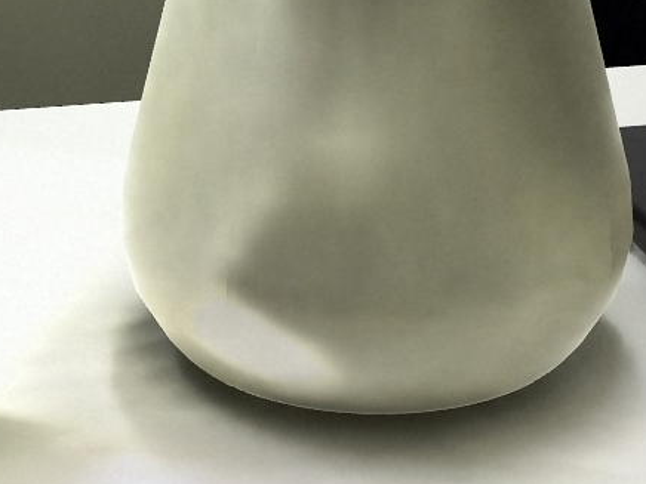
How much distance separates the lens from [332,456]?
1.136ft

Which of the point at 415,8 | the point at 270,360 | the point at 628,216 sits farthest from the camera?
the point at 628,216

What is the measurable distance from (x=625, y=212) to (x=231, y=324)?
95 millimetres

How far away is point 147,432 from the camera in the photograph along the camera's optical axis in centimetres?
35.6

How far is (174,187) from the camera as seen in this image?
353mm

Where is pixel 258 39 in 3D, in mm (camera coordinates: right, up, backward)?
(-13, 42, -335)

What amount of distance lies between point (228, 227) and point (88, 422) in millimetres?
57

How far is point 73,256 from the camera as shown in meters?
0.447

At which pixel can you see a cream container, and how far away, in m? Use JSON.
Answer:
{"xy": [341, 62], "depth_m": 0.330}

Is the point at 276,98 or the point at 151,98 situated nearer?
the point at 276,98

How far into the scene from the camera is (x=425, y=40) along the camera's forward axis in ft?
1.080

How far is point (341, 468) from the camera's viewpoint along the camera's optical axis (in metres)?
0.342

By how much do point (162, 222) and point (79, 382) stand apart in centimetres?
4.8

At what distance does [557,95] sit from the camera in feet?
1.132

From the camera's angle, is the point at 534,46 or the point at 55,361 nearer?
the point at 534,46

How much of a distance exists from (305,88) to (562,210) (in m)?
0.062

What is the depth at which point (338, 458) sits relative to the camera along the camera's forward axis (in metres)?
0.346

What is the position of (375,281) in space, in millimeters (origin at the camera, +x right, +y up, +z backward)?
(11, -8, -335)
